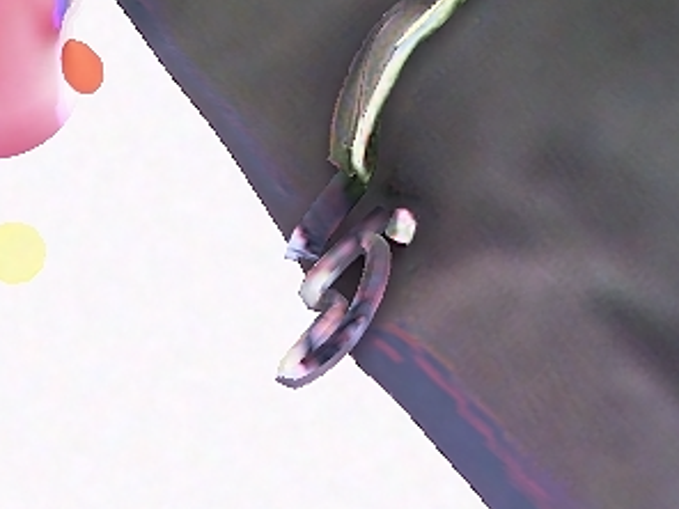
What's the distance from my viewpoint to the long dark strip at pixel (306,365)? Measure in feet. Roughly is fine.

4 ft

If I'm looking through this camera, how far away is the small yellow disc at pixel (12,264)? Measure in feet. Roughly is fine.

4 ft

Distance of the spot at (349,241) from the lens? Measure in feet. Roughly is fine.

4 ft

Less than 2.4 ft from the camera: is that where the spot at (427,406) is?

no

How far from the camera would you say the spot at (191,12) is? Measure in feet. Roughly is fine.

4 ft

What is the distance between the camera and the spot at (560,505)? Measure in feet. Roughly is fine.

4 ft

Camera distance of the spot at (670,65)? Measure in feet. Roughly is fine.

4 ft

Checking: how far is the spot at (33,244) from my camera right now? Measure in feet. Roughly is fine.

4 ft

